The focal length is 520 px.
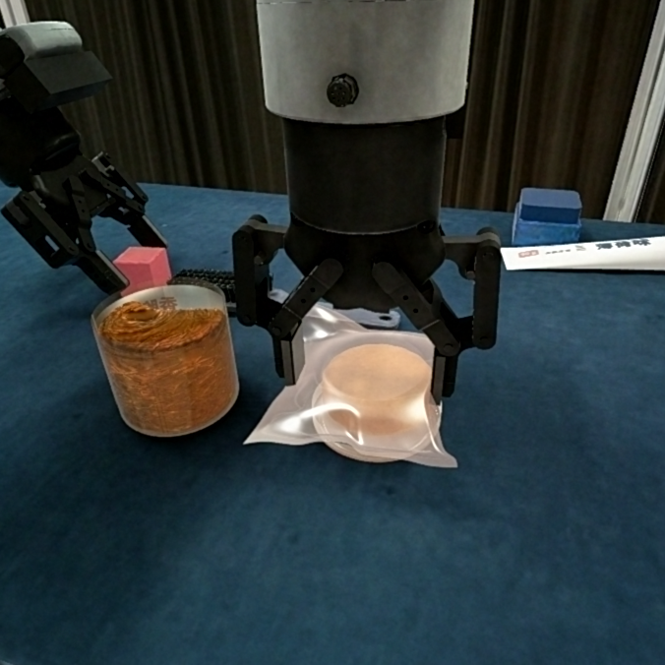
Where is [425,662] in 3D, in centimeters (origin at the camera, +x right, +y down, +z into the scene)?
(3.9, 13.7, 21.8)

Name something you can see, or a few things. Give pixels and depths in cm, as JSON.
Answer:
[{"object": "blue block", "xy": [548, 218], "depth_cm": 53.8}, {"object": "clear snack tub", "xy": [168, 387], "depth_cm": 30.8}, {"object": "bagged food", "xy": [340, 379], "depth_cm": 30.6}]

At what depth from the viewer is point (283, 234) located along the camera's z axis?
0.273 meters

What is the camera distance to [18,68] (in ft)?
1.195

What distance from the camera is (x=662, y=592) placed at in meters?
0.239

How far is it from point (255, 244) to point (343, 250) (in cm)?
4.8

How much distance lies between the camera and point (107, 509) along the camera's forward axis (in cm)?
28.8

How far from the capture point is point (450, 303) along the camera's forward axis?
466mm

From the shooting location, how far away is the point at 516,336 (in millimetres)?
418

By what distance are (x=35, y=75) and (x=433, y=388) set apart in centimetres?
34.7

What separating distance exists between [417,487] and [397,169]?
17.5 cm

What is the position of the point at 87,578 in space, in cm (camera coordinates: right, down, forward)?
(-11.8, 11.9, 25.4)

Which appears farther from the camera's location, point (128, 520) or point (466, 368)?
point (466, 368)

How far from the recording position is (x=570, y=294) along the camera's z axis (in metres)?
0.473

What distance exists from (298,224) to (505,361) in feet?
0.687

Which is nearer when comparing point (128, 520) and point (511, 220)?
point (128, 520)

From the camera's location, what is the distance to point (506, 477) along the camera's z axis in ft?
0.977

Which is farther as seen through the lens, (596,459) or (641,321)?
(641,321)
